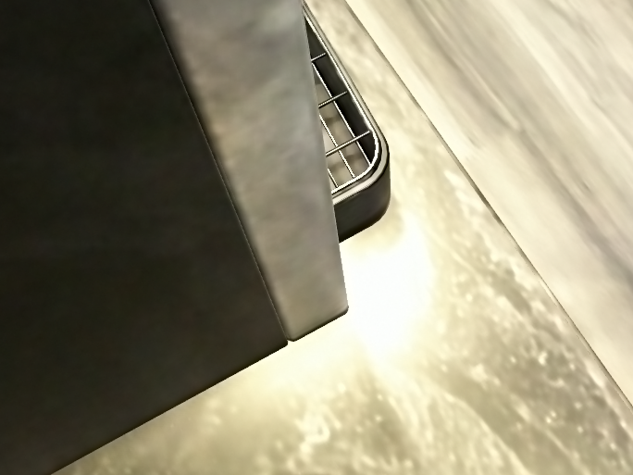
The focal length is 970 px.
Which sits closer to the camera, point (560, 46) or point (145, 406), in this frame?
Answer:
point (145, 406)
How far is the metal rack at pixel (316, 34) away from point (145, 406)? I need it in inches.
Answer:
7.5 inches
How far is it from point (560, 46) over to point (388, 118)? I need it in inches.
Answer:
42.3 inches
What's the distance from my viewpoint to point (434, 196)? I need it in inches.
Answer:
18.9 inches
Please compare point (507, 196) and point (388, 118) and say which is nearer to the camera.
Answer:
point (388, 118)
Please tell me the depth of the metal rack at pixel (316, 34) as seen from the camera. I need it in inches.
Answer:
18.2 inches
Find the distance between point (100, 445) and the camera. I need it in inches.
Answer:
17.5 inches
Check: point (181, 180) nearer than 4.9 inches to camera?
Answer:
no
